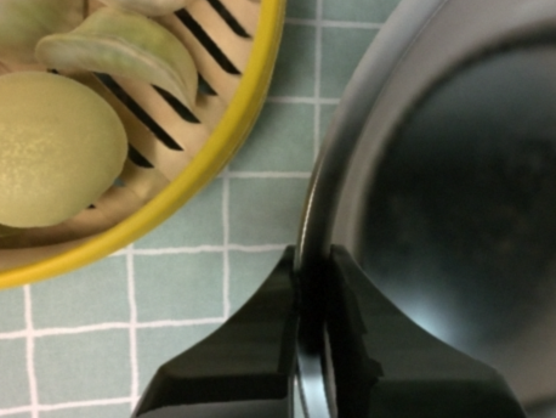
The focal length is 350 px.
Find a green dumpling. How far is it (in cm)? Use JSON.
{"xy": [134, 44], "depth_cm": 11.9}
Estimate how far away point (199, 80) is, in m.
0.172
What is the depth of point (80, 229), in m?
0.145
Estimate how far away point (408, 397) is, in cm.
4.8
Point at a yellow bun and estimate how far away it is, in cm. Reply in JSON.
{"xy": [52, 165], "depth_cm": 10.6}
